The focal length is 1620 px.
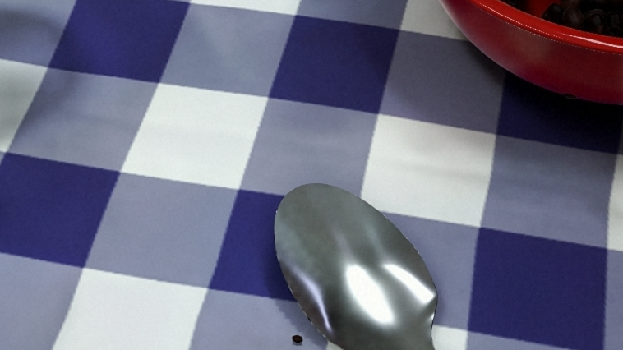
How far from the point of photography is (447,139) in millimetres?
542

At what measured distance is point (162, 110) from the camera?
0.55 meters

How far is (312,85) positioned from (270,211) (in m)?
0.06

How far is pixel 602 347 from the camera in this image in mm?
484

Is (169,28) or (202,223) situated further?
(169,28)

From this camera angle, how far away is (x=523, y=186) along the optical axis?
52.8 cm

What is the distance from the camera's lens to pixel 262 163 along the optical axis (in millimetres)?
532

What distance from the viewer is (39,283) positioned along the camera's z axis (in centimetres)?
49.5

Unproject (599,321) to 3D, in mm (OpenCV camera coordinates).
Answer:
(87, 44, 490)

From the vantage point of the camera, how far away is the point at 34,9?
58.2 cm

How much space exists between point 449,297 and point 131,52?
0.15 meters

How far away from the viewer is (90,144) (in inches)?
21.12

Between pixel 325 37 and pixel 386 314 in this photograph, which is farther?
pixel 325 37

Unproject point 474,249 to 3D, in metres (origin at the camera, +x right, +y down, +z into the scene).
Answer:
(0.051, 0.023, 0.509)

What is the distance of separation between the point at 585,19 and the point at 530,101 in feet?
0.12

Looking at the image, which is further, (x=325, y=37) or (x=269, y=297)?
(x=325, y=37)

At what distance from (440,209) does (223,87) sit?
90 millimetres

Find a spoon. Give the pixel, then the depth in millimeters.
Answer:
(393, 302), 489 millimeters
